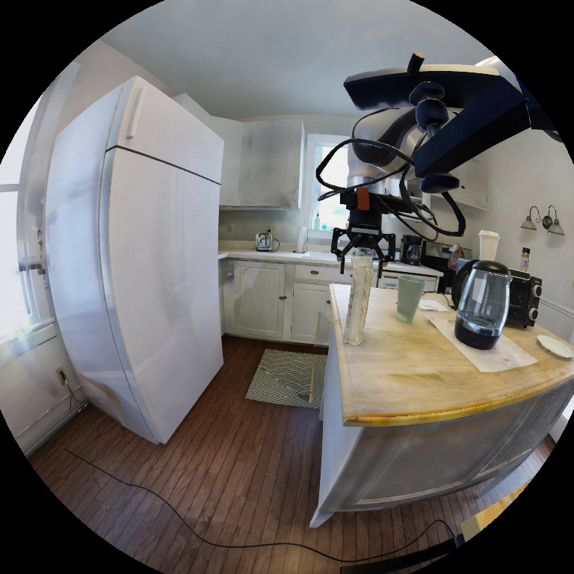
> how far away is the white lidded paper cup @ (x=485, y=248) from the camera in this shot
Round it.
about 52 cm
> I need to know which of the black glass electric kettle @ (x=473, y=326) and the point at (x=445, y=309) is farther from the camera.
the point at (x=445, y=309)
> camera to the point at (x=395, y=326) distance pls
Round it.
about 53 cm
